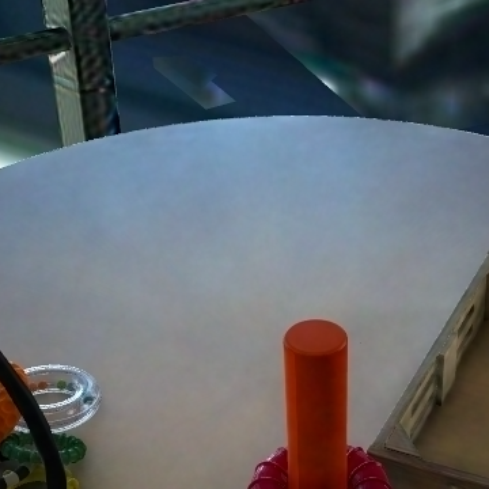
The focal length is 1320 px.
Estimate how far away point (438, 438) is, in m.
1.004
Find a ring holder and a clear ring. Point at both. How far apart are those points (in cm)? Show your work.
Ring holder: at (317, 444), depth ≈ 82.1 cm
Clear ring: at (80, 393), depth ≈ 102.3 cm
Gap in the image plane ≈ 17.6 cm
Depth gap = 102.3 - 82.1 = 20.2 cm
Straight-line distance = √(gap in the image plane² + depth gap²) = √(17.6² + 20.2²) = 26.8 cm
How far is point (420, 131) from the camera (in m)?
1.431
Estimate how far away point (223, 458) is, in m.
0.998
